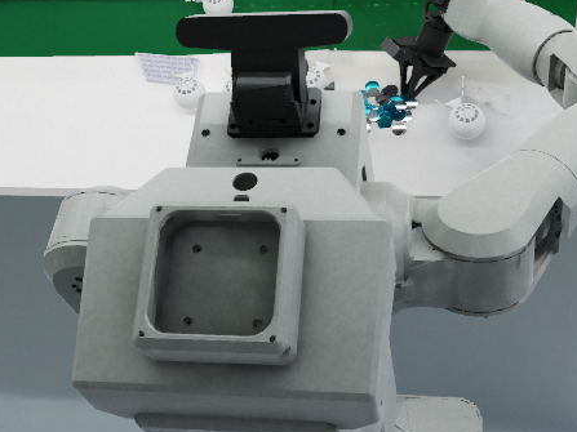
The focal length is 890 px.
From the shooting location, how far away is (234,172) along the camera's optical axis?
83.2 centimetres

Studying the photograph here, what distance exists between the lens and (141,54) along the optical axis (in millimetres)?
1856

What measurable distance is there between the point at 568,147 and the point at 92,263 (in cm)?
56.2

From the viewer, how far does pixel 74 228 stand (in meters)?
0.99

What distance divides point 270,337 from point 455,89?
1.10 metres

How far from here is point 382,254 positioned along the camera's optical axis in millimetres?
753

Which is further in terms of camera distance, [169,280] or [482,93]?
[482,93]

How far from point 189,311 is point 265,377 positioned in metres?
0.09

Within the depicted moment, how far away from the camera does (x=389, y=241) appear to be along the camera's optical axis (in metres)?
0.76

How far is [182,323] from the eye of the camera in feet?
2.47

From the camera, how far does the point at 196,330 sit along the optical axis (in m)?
0.75

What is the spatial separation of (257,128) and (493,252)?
10.79 inches

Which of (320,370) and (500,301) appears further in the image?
(500,301)

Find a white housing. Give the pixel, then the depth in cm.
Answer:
[211,3], 188.4 cm

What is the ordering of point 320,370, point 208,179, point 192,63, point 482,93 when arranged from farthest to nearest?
point 192,63 > point 482,93 > point 208,179 > point 320,370

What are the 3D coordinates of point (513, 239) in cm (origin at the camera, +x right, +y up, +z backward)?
(22.9, -2.4, -90.2)

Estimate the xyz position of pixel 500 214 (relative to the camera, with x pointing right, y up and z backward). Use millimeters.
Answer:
(221, 1, -923)

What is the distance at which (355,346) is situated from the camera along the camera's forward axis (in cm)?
72.8
